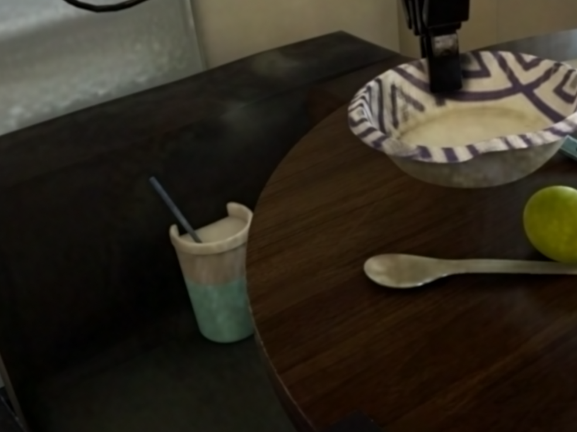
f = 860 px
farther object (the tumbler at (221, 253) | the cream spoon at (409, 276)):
the tumbler
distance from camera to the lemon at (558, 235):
0.531 meters
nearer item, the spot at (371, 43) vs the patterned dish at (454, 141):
the patterned dish at (454, 141)
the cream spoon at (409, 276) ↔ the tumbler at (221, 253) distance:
1.029 meters
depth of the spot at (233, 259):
1.584 meters
